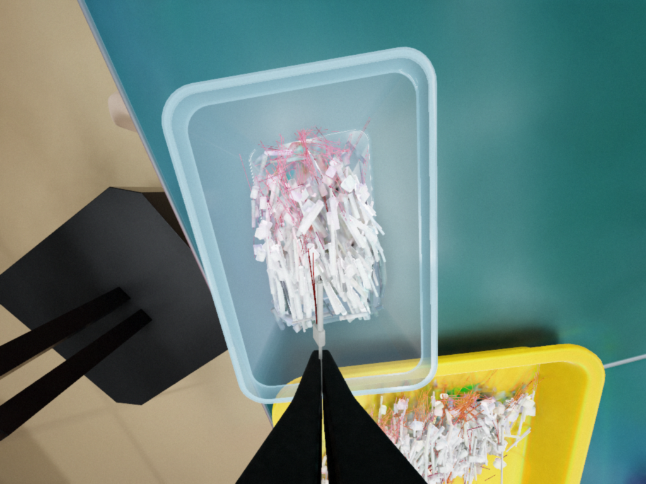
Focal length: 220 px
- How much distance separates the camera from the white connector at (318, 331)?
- about 8.1 centimetres
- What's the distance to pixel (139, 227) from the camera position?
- about 65.5 centimetres
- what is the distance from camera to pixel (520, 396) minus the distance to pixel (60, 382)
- about -27.5 centimetres
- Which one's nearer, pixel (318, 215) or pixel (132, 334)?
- pixel (318, 215)
